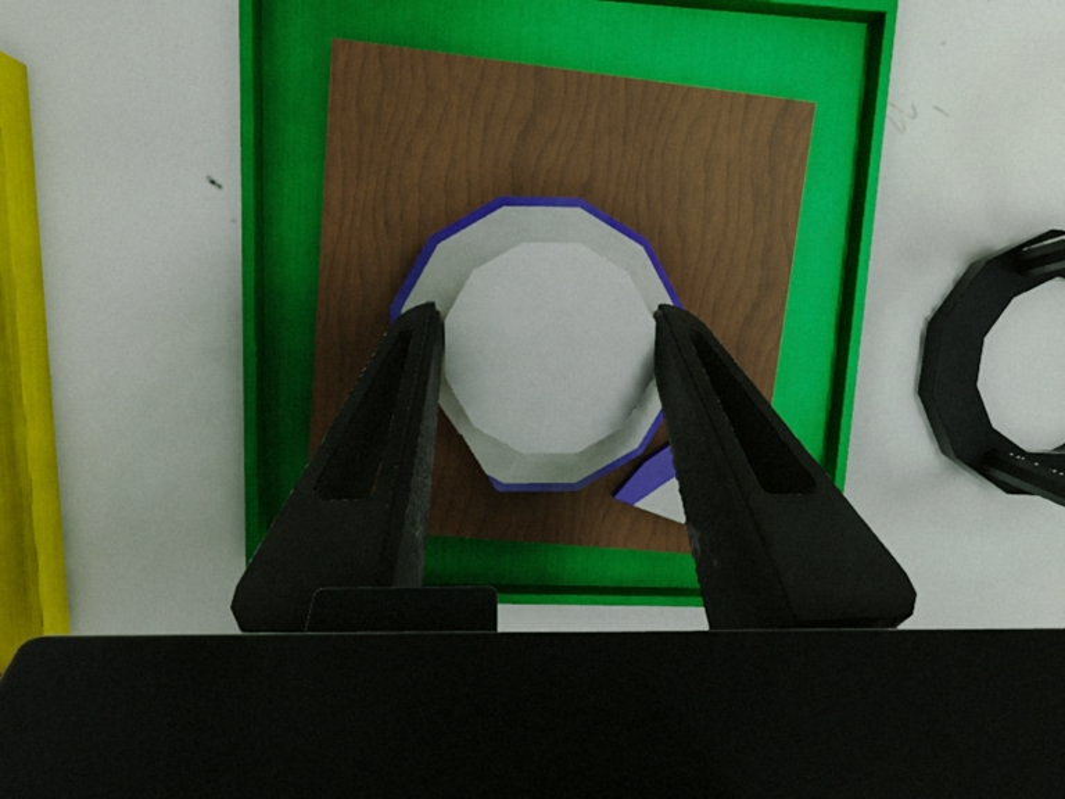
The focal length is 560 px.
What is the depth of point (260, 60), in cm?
16.8
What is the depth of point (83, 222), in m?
0.176
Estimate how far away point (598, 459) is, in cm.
14.4
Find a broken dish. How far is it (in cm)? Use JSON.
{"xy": [556, 267], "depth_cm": 11.5}
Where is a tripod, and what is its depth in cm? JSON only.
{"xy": [953, 398], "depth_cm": 19.2}
